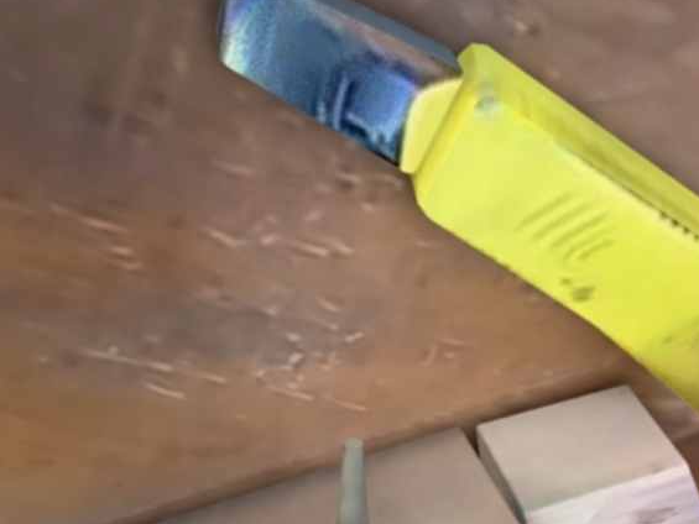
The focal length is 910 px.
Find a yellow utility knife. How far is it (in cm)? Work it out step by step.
Pixel: (457, 156)
Edges: (474, 246), (575, 108)
Apparent size = √((575 − 474)² + (246 − 108)²) = 171 px
Physical size ≈ 3.1 cm
Distance = focal length × physical size ÷ apparent size = 910 × 3.1 ÷ 171 = 16.5 cm
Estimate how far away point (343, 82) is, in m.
0.143
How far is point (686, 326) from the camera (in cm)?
19.7
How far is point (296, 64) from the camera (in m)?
0.139
